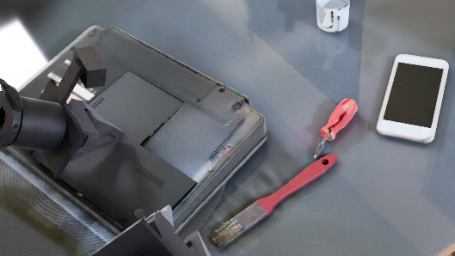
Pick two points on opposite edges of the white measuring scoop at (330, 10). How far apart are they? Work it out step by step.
Real size ≈ 4.7 cm
Edge pixels: (316, 10), (349, 10)
Apparent size = 349 - 316 = 33 px
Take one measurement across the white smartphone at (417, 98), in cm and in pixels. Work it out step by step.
Real size ≈ 7.1 cm
Edge pixels: (386, 92), (441, 103)
Apparent size = sqrt((441 - 386)^2 + (103 - 92)^2) = 56 px
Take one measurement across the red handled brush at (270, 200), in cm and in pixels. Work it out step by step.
Real size ≈ 19.1 cm
Edge pixels: (213, 242), (335, 155)
Apparent size = sqrt((335 - 213)^2 + (242 - 155)^2) = 150 px
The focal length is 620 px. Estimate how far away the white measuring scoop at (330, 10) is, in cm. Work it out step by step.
Depth = focal length * real size / apparent size = 620 * 4.7 / 33 = 88.3 cm
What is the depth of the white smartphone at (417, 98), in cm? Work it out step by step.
Depth = focal length * real size / apparent size = 620 * 7.1 / 56 = 78.6 cm
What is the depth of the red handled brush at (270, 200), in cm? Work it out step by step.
Depth = focal length * real size / apparent size = 620 * 19.1 / 150 = 78.9 cm
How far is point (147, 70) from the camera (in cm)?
87.2
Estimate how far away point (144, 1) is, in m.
1.038
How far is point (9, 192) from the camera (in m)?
0.818
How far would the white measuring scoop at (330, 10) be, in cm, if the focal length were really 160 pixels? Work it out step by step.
Depth = focal length * real size / apparent size = 160 * 4.7 / 33 = 22.8 cm
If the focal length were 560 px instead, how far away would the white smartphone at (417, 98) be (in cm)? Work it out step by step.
Depth = focal length * real size / apparent size = 560 * 7.1 / 56 = 71.0 cm
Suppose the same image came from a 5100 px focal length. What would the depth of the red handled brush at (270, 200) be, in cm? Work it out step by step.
Depth = focal length * real size / apparent size = 5100 * 19.1 / 150 = 649.4 cm
